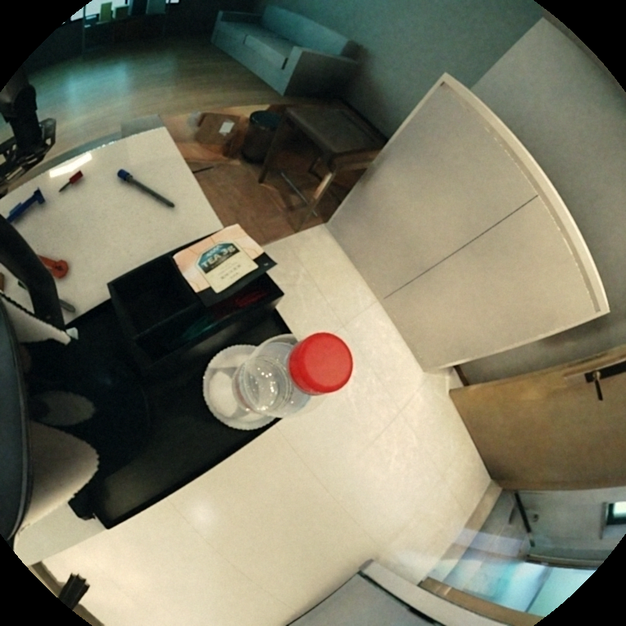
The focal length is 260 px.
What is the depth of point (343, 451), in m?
1.18
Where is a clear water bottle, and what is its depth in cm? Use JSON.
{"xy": [271, 387], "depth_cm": 15.7}
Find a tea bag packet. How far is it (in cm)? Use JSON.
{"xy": [218, 275], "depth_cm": 26.5}
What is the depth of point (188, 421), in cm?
27.1
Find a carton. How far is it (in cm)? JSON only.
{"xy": [219, 133], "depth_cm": 141.0}
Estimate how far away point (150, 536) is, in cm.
69.4
